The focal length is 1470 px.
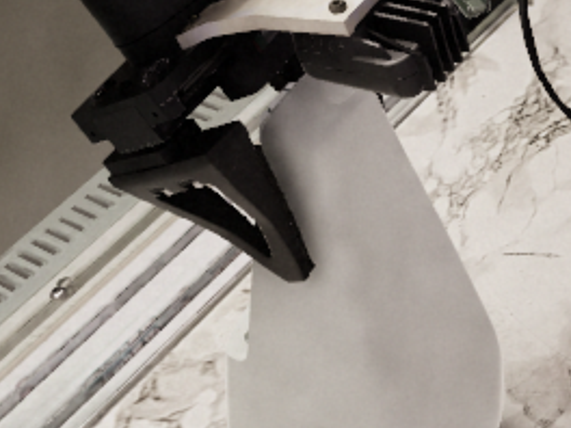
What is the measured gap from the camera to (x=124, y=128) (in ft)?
1.739

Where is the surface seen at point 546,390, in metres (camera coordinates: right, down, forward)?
(0.125, 0.085, 0.706)

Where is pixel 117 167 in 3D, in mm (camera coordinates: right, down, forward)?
(-63, -17, 552)

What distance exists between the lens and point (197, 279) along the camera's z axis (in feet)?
2.611

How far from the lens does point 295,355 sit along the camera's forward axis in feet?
1.984

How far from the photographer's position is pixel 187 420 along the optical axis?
71.7 centimetres

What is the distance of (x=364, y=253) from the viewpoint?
56.1 centimetres

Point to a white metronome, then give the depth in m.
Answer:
[323,394], 0.610 m

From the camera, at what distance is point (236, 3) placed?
0.504 meters

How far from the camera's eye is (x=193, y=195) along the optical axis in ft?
1.846

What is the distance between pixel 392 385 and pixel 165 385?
0.586ft

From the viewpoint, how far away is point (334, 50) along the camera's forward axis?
1.594 ft
